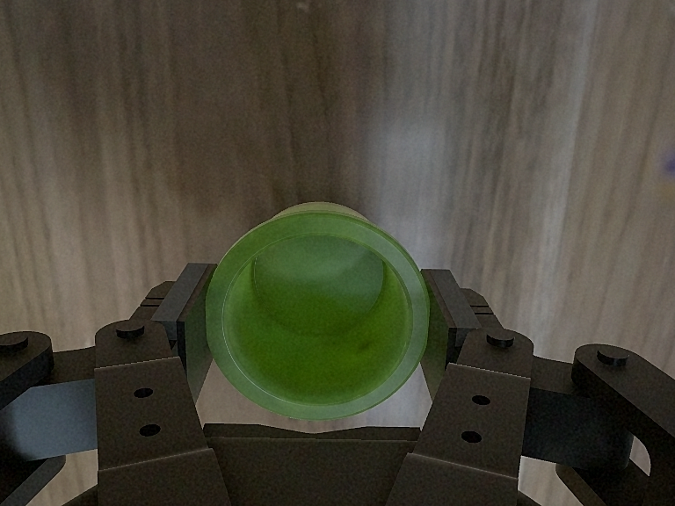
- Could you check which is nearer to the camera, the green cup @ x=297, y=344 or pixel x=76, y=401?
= pixel x=76, y=401
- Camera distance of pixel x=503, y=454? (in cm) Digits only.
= 7.3
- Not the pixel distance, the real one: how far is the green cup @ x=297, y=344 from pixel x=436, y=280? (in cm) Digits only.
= 4.7
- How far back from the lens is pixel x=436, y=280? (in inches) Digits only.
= 5.7
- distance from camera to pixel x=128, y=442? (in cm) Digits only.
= 7.3
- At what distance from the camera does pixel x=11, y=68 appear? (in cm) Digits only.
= 17.3
